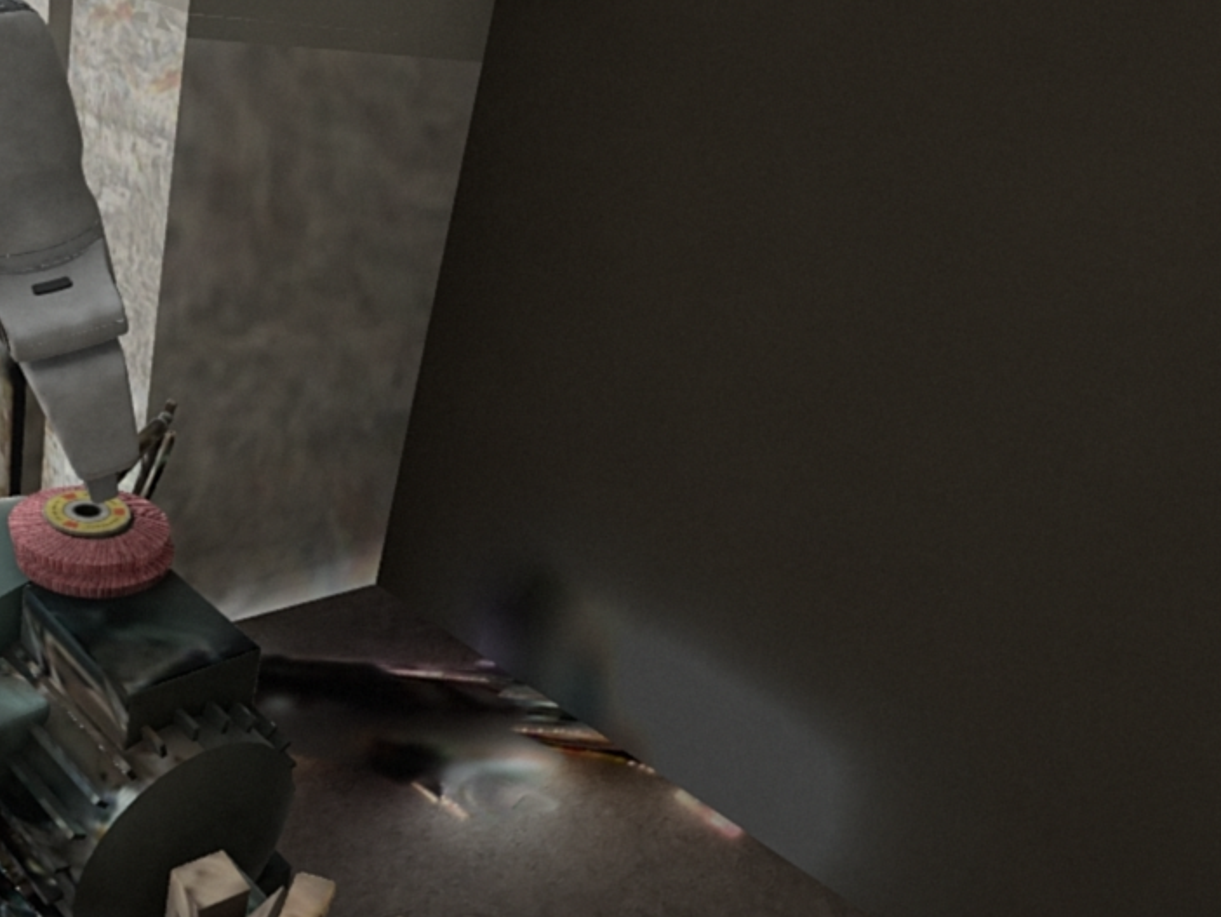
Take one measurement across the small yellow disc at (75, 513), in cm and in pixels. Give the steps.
Real size ≈ 5.5 cm
Edges: (43, 513), (130, 513)
Apparent size = 130 - 43 = 87 px
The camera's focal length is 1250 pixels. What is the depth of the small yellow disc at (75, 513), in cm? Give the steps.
Depth = focal length · real size / apparent size = 1250 · 5.5 / 87 = 79.0 cm
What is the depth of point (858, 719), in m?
0.990
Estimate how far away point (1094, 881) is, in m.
0.897
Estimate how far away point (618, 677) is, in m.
1.136
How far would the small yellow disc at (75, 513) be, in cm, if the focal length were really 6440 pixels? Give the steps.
Depth = focal length · real size / apparent size = 6440 · 5.5 / 87 = 407.1 cm
